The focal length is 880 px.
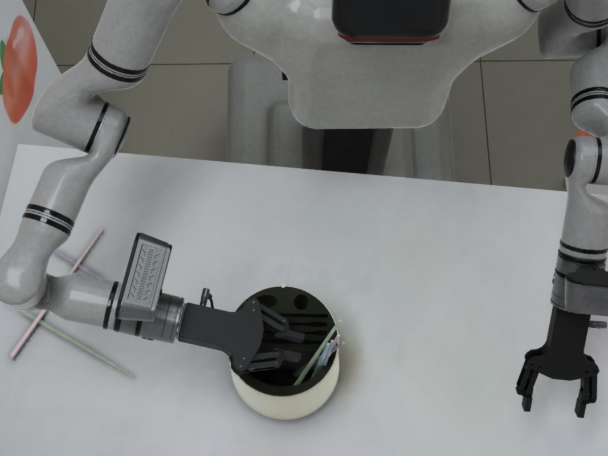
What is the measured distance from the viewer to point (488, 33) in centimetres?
98.5

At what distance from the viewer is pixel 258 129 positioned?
1908mm

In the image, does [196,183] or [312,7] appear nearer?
[312,7]

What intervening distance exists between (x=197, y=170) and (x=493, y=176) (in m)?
1.032

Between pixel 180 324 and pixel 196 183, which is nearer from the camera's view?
pixel 180 324

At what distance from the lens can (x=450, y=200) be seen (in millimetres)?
1402

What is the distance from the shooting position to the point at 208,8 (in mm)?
2383

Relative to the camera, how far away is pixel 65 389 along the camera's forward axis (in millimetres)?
1299

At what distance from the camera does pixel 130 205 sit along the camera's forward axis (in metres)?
1.398

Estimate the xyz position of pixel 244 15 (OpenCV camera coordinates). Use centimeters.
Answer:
(-6.6, -23.5, 96.6)

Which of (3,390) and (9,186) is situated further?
(9,186)

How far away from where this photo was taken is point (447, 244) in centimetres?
137.8

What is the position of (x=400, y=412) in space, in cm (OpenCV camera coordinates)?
(14.1, 27.1, 129.0)

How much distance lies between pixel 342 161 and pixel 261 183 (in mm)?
336

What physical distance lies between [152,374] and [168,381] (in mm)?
26

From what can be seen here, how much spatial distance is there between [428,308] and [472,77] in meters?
1.129

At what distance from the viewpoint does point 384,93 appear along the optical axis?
107.8 cm
